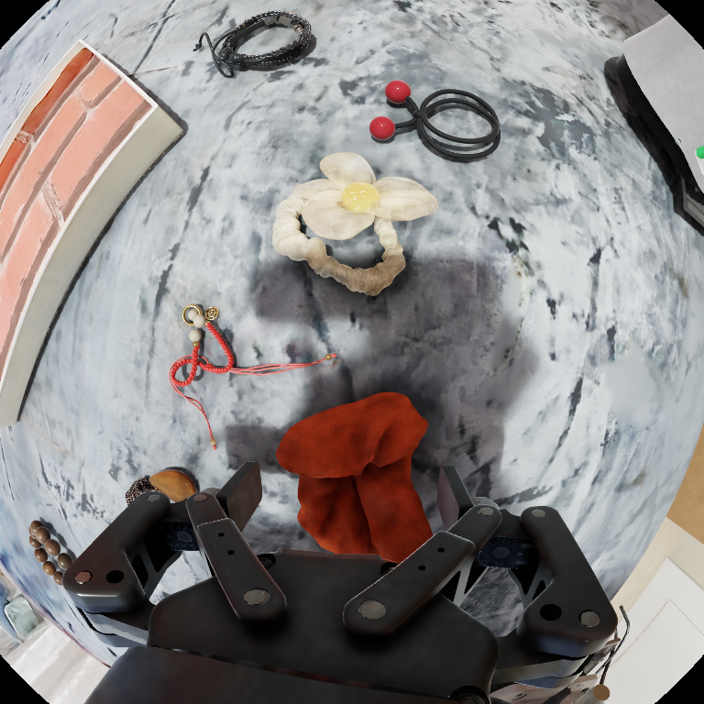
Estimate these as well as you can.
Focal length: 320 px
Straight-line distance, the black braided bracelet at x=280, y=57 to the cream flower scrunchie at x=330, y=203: 13.1 cm.
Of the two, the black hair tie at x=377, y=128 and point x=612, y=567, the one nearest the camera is the black hair tie at x=377, y=128.
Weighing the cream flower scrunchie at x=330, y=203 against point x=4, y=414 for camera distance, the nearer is the cream flower scrunchie at x=330, y=203.
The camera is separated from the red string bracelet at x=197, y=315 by 16.0 cm.
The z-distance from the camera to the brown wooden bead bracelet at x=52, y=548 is 18.3 cm.
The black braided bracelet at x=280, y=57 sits 14.5 cm from the camera.
